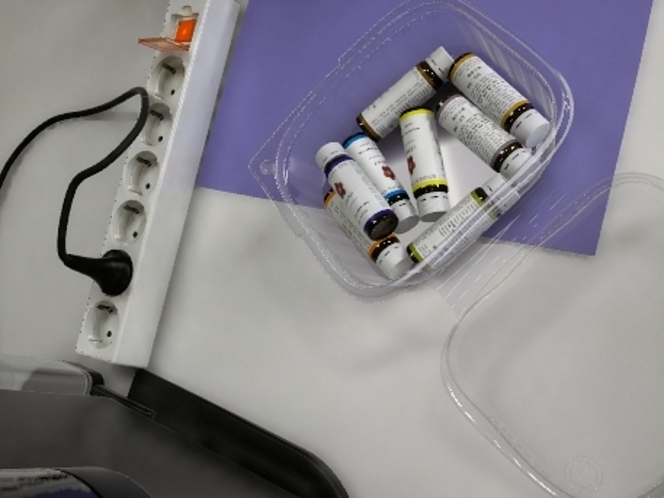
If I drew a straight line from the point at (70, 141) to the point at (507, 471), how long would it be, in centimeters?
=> 50.8 cm
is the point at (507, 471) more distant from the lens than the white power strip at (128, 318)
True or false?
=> False
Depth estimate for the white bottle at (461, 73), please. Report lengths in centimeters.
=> 52.8 cm
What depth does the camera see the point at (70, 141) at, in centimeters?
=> 75.5 cm
